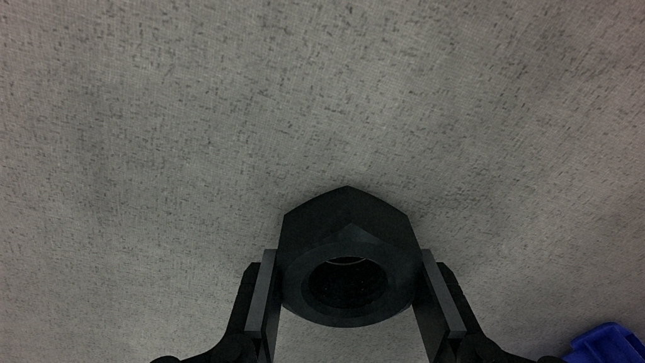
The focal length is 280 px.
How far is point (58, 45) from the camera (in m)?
0.093
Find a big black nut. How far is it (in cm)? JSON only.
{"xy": [363, 304], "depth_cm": 12.3}
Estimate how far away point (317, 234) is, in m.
0.101
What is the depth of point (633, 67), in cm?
9.6
